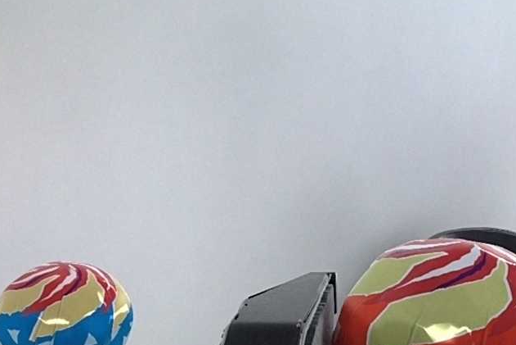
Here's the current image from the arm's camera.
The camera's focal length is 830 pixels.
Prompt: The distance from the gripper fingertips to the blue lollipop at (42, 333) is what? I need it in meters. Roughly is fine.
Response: 0.08 m

